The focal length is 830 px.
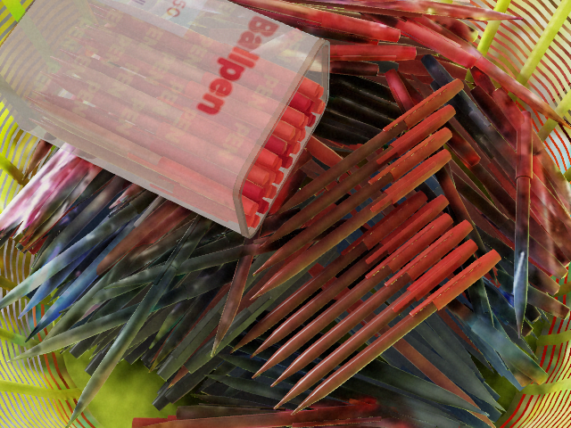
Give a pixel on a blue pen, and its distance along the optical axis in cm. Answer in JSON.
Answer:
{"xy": [91, 269], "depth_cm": 45.4}

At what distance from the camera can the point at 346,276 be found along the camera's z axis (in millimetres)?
462

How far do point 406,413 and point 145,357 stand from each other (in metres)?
0.15

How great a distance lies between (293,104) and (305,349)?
0.14 metres

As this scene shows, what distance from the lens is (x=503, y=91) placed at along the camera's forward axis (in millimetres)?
500

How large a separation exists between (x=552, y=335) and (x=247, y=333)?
181 mm

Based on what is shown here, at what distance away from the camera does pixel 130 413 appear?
1.630 ft

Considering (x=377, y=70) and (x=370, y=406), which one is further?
(x=377, y=70)

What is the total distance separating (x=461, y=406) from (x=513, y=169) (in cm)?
14.1

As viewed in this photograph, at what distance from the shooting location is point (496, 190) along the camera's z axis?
1.642ft

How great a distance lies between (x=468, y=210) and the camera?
0.51 m

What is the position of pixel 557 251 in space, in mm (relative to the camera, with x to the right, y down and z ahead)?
(158, 22, 485)

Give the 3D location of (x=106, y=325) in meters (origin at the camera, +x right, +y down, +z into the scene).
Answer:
(-0.095, 0.059, 0.441)

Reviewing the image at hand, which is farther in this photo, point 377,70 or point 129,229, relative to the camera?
point 377,70

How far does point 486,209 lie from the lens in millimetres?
494

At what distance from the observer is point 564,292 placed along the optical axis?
500 mm

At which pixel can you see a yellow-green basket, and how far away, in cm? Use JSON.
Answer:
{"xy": [499, 7], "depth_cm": 50.0}

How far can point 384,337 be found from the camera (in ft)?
1.46
